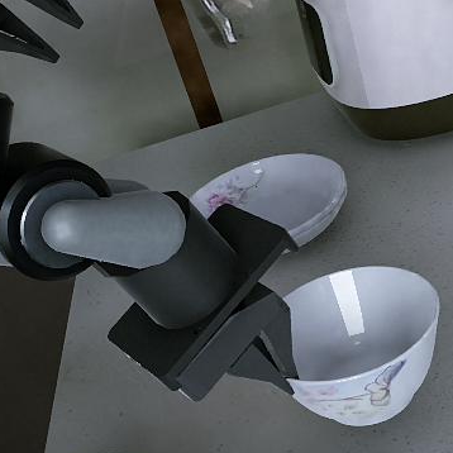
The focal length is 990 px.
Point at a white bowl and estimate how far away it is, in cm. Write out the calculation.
Position in the image: (347, 341)
Edges: (360, 267), (363, 424)
Apparent size = sqrt((363 - 360)^2 + (424 - 267)^2) = 157 px
Physical size ≈ 10.3 cm
Depth = focal length * physical size / apparent size = 990 * 10.3 / 157 = 64.9 cm
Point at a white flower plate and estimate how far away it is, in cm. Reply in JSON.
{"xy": [303, 235], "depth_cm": 80.4}
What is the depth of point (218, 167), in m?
1.029
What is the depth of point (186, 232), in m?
0.488
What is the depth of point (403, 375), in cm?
55.7
